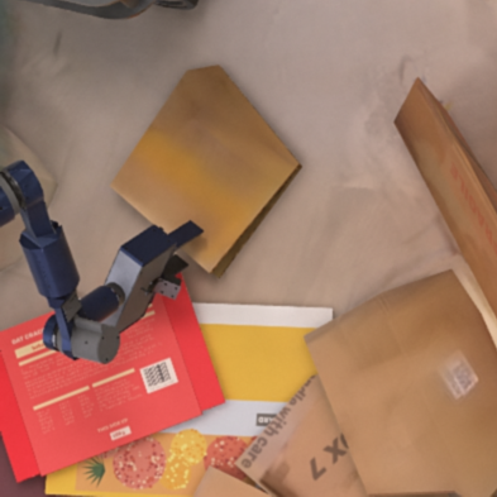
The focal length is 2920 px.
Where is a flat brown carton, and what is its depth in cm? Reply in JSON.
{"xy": [411, 404], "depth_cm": 419.5}
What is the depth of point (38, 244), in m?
3.870
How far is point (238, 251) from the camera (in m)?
4.314
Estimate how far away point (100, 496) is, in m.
4.260
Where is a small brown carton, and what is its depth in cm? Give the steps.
Position in the image: (218, 187)
Opposite edges: (151, 122), (270, 210)
Size in the image = sqrt((270 - 151)**2 + (210 - 122)**2) = 148 px
True size ~ 22.5 cm
Depth = focal length * true size / size in the image = 2920 * 22.5 / 148 = 443.9 cm
